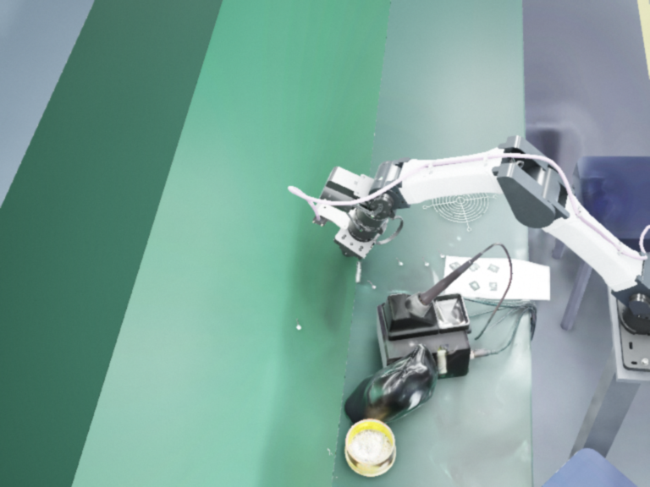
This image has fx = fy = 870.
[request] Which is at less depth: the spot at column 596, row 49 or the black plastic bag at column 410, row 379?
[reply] The black plastic bag at column 410, row 379.
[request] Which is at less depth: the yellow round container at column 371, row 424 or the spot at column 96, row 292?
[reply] The yellow round container at column 371, row 424.
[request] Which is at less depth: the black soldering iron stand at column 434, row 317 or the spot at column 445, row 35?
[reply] The black soldering iron stand at column 434, row 317.
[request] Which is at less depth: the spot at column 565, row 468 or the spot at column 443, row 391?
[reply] The spot at column 443, row 391.
